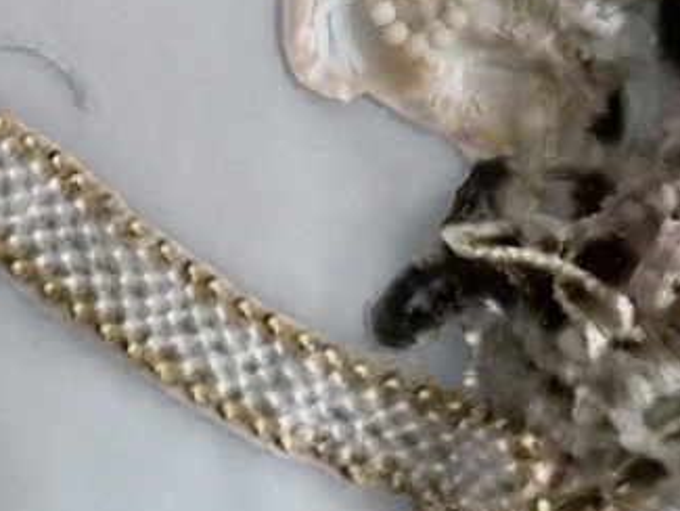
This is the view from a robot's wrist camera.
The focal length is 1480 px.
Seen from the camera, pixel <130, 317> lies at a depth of 27.1 centimetres.
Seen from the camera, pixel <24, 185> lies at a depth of 27.0 centimetres.
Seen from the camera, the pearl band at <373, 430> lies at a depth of 28.1 centimetres.
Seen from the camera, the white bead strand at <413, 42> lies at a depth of 26.4 centimetres.
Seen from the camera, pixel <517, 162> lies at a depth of 27.7 centimetres.
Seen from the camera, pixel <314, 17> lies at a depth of 26.9 centimetres.
